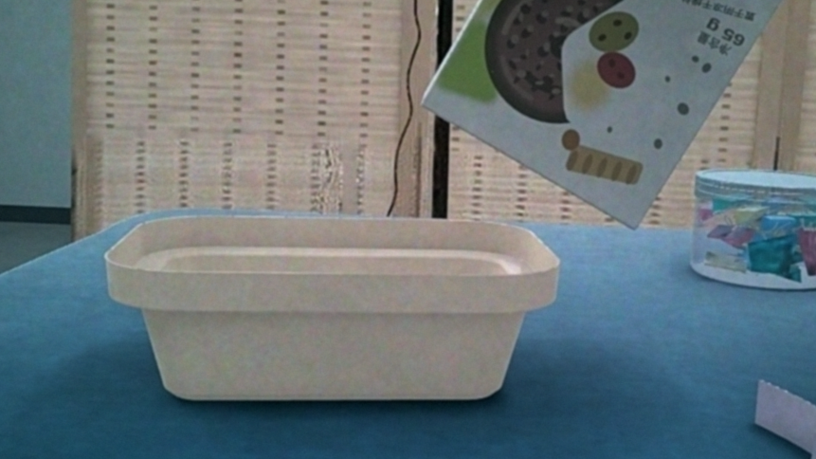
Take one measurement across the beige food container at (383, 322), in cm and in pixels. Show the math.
Actual size ≈ 15.7 cm
Opposite edges: (136, 307), (541, 307)
Apparent size = 541 - 136 = 405 px
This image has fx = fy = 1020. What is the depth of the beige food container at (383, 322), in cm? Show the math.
Distance from the camera = focal length · actual size / apparent size = 1020 · 15.7 / 405 = 39.5 cm
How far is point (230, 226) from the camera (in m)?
0.51
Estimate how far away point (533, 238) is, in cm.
48.5
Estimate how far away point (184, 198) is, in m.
1.39
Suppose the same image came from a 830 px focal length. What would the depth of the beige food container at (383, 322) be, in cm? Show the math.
Distance from the camera = focal length · actual size / apparent size = 830 · 15.7 / 405 = 32.2 cm
